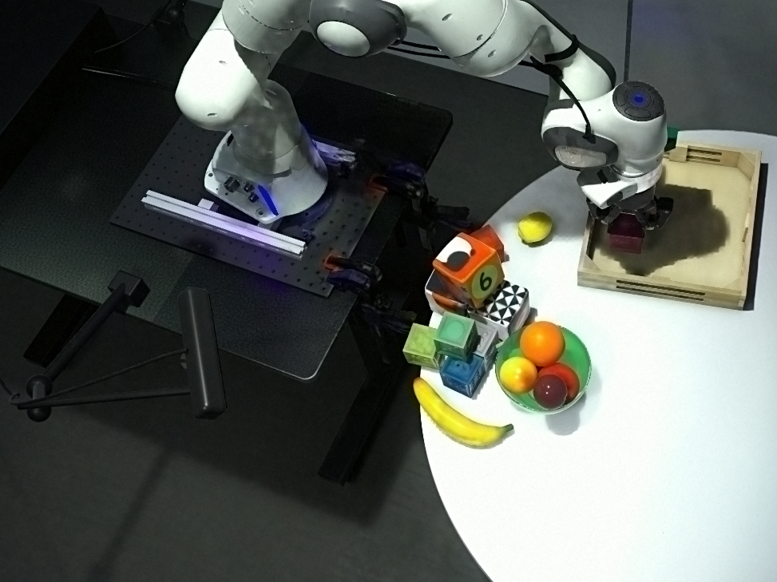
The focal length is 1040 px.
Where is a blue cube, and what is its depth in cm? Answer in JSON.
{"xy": [462, 380], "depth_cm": 167.4}
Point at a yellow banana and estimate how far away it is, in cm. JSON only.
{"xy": [490, 434], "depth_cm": 165.1}
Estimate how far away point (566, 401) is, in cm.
164.5
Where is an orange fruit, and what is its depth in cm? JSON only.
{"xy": [547, 339], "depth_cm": 162.4}
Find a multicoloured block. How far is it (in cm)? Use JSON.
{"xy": [461, 263], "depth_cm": 164.8}
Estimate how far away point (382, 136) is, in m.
1.967
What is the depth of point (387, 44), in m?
1.311
